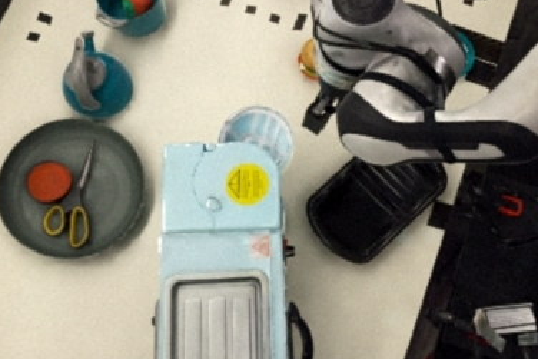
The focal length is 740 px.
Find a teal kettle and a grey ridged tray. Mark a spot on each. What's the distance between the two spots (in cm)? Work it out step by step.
Teal kettle: pixel (85, 100), depth ≈ 126.2 cm
Grey ridged tray: pixel (195, 338), depth ≈ 105.4 cm
Gap in the image plane ≈ 42.5 cm
Depth gap = 126.2 − 105.4 = 20.8 cm
Straight-line distance = √(gap in the image plane² + depth gap²) = √(42.5² + 20.8²) = 47.3 cm
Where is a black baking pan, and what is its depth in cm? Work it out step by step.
Location: (369, 205)
Edge pixels: (345, 164), (406, 228)
Apparent span = √((406 − 345)² + (228 − 164)²) = 88 px
True span ≈ 15.5 cm
Depth = focal length × true span ÷ apparent span = 740 × 15.5 ÷ 88 = 130.3 cm
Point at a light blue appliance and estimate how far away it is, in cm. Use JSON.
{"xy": [226, 219], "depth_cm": 108.9}
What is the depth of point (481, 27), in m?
1.420
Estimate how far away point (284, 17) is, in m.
1.410
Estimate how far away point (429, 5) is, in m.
1.429
